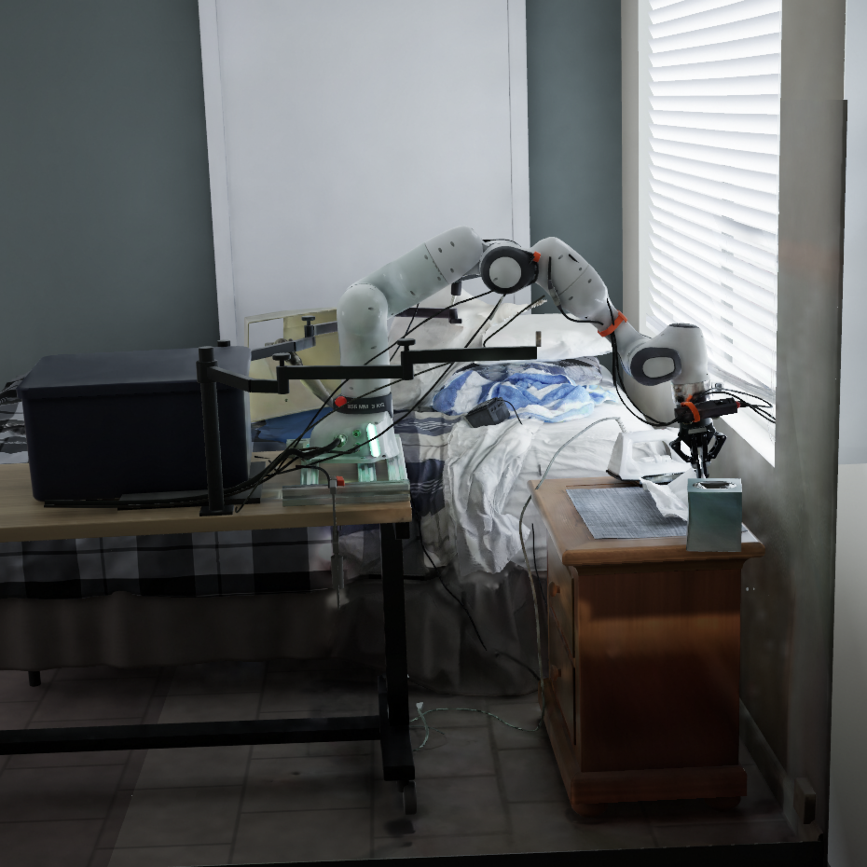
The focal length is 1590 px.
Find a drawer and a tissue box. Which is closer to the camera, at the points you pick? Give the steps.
Drawer: at (564, 675), depth ≈ 365.3 cm
Tissue box: at (707, 531), depth ≈ 327.0 cm
Comparison: 327.0 < 365.3
Answer: tissue box
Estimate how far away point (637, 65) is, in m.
5.102
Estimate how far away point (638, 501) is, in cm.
369.6
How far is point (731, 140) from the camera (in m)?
3.961
